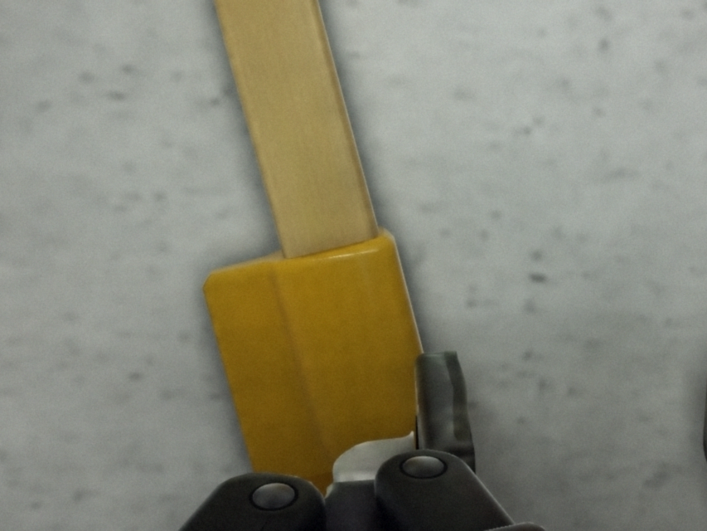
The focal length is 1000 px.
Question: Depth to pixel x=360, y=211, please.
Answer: 7.0 in

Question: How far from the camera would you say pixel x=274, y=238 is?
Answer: 7.3 in

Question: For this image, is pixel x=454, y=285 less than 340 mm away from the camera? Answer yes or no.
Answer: Yes

